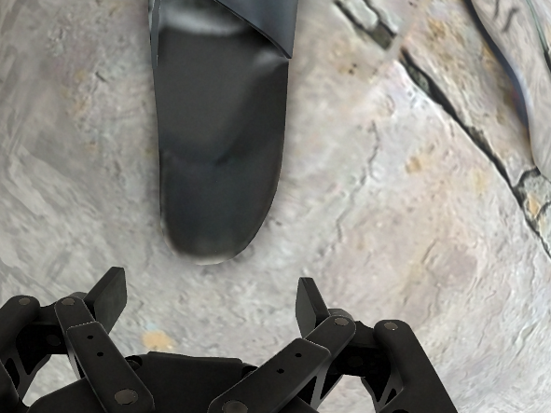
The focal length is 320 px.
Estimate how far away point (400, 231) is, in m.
0.245
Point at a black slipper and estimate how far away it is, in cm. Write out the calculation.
Location: (231, 91)
Edge pixels: (154, 90), (286, 90)
Span in pixels = 286 - 154 = 132 px
True span ~ 9.1 cm
Depth = focal length * true span / span in pixels = 320 * 9.1 / 132 = 22.1 cm
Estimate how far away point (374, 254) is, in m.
0.248
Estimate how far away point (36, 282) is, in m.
0.242
